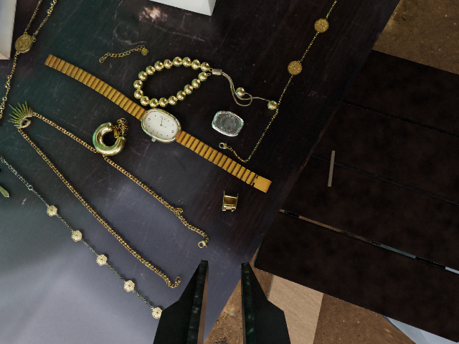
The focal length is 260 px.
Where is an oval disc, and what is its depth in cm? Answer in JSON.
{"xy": [227, 120], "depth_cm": 19.9}
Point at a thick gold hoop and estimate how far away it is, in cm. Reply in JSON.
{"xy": [101, 130], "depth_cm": 19.9}
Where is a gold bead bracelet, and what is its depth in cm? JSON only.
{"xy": [205, 67], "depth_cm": 19.9}
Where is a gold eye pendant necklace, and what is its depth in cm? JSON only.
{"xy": [31, 114], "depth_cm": 20.8}
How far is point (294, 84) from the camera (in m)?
0.20
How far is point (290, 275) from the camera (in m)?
0.43
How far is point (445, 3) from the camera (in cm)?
89.1
